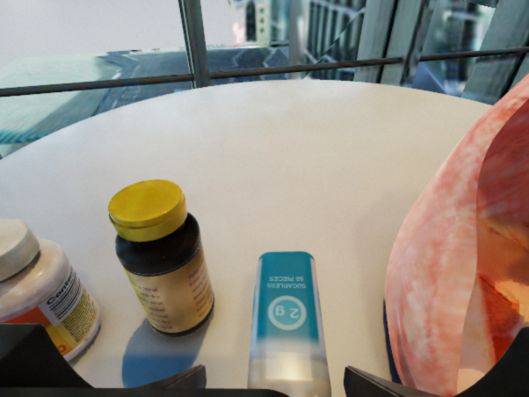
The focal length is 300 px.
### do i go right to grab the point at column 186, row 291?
nope

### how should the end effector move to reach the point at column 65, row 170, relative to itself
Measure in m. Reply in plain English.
0.280 meters left, 0.025 meters up and 0.283 meters forward to reach the point at column 65, row 170.

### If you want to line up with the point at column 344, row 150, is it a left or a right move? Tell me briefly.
I'm going with right.

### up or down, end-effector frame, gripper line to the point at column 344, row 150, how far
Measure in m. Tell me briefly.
0.043 meters up.

